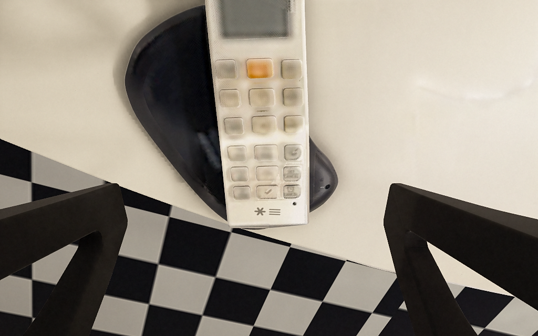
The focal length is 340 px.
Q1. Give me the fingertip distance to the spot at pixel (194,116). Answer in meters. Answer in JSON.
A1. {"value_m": 0.099}

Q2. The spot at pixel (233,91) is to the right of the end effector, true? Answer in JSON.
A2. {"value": false}

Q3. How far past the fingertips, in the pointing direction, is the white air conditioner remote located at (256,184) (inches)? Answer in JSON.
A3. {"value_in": 2.8}

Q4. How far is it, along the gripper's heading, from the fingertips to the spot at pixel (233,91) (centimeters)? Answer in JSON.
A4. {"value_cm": 7.0}

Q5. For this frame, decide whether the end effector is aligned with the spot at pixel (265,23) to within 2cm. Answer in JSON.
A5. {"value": false}

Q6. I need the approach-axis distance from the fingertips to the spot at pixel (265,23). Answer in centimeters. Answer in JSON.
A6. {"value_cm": 7.2}

